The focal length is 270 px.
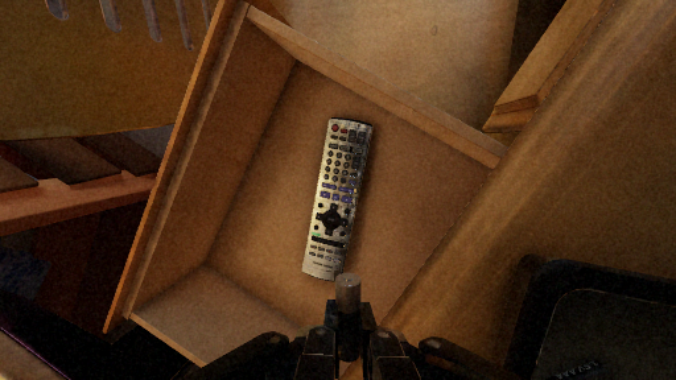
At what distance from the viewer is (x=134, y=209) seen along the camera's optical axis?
1.00m

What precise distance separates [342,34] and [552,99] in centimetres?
42.3

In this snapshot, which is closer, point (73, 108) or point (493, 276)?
point (493, 276)

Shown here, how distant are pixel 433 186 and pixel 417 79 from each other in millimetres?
244

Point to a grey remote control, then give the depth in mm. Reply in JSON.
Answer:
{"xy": [333, 235], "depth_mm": 318}

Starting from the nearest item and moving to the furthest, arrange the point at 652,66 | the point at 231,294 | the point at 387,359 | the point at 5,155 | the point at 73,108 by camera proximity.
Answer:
1. the point at 387,359
2. the point at 652,66
3. the point at 73,108
4. the point at 231,294
5. the point at 5,155

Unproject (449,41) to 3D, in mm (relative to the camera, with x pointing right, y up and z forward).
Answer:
(182, 242, 438)

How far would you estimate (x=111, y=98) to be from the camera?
0.26 m

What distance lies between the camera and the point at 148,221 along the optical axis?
242 mm

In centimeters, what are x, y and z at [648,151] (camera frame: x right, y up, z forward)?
(14.5, 1.8, 12.5)

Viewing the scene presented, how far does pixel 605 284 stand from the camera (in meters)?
0.09

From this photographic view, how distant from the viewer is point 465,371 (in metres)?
0.09

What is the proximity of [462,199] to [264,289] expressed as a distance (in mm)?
287

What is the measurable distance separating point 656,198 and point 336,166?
239 millimetres

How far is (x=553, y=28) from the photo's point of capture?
0.712 ft

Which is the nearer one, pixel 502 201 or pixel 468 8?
pixel 502 201

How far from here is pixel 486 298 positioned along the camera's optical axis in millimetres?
154

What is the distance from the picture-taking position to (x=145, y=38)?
28.9 centimetres
